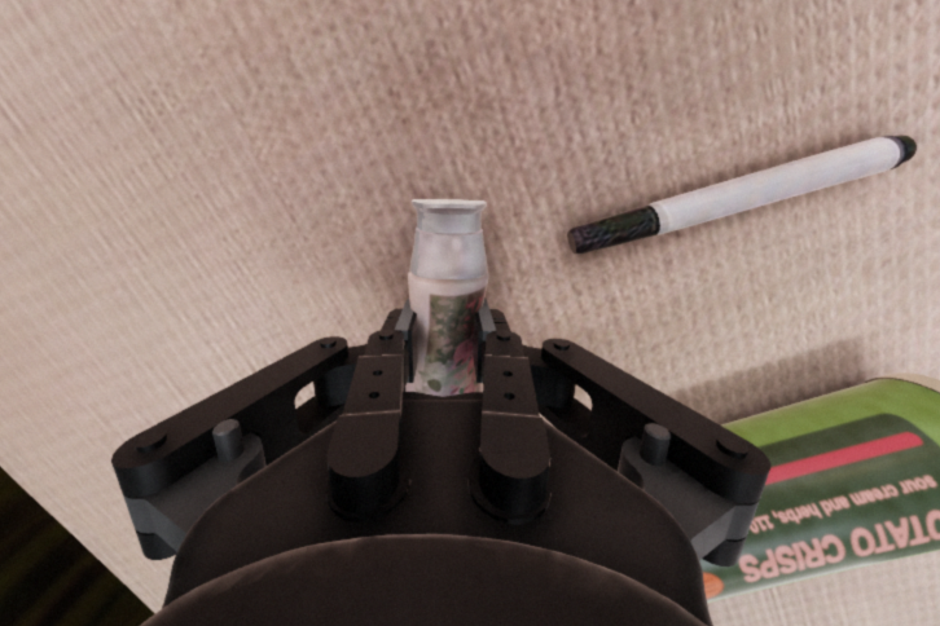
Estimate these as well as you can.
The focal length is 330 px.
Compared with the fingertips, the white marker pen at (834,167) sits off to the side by 165 millimetres to the right.
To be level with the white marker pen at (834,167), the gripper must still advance 9 millimetres.
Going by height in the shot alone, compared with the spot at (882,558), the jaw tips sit higher.
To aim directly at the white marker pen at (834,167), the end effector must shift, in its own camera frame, up.
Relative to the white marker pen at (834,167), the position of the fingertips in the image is lower.
